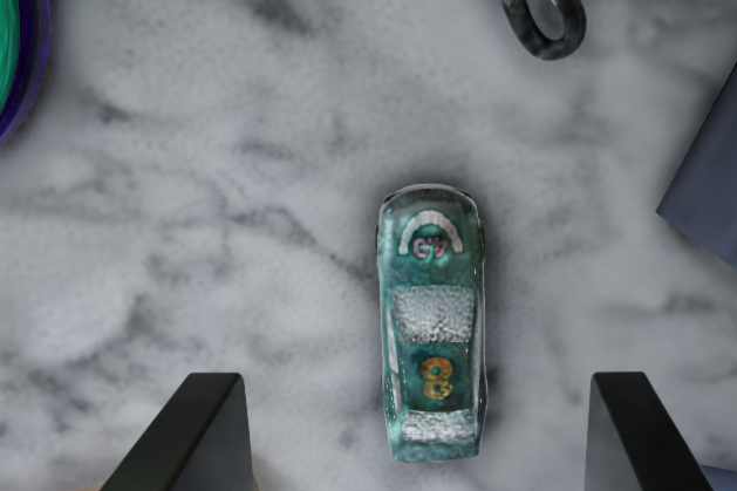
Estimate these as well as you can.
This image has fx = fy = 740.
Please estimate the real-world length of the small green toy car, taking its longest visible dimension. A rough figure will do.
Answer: Roughly 7 centimeters.
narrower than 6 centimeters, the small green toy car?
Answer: yes
